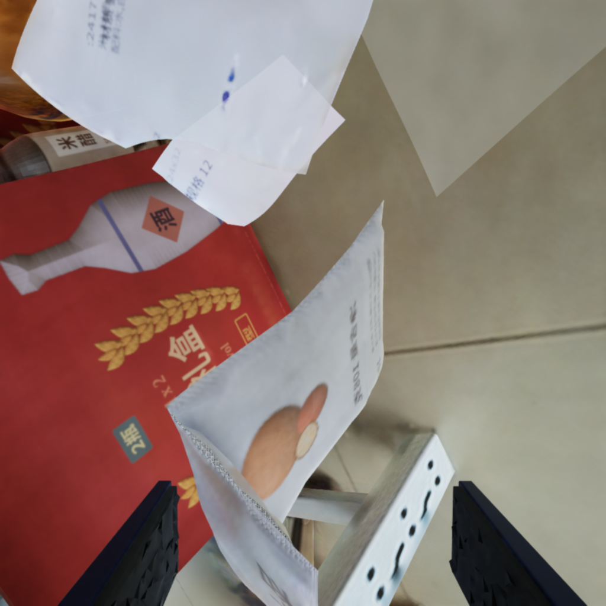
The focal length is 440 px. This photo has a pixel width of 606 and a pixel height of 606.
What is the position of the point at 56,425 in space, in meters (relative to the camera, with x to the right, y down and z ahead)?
(-0.167, 0.083, 0.298)

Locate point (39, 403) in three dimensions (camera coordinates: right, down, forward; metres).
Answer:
(-0.176, 0.067, 0.293)

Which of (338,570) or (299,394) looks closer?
(299,394)

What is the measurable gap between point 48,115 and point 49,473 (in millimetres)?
291

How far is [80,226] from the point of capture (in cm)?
33.3

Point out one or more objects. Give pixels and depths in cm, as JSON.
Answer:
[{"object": "white snack packet", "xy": [318, 370], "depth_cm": 17.5}, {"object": "white metal shelf rack", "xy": [358, 565], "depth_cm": 32.1}]

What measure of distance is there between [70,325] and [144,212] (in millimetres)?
114

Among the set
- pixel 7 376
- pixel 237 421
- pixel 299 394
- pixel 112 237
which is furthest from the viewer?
pixel 112 237

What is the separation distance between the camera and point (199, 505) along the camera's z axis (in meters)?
0.360

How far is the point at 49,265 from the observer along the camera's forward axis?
0.313m

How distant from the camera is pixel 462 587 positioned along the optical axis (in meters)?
0.116

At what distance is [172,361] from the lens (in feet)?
1.206

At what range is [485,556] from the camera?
0.102 metres

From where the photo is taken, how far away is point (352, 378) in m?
0.219

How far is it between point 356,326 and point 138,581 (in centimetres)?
13.5

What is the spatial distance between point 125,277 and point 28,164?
138mm

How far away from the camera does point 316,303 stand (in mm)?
168
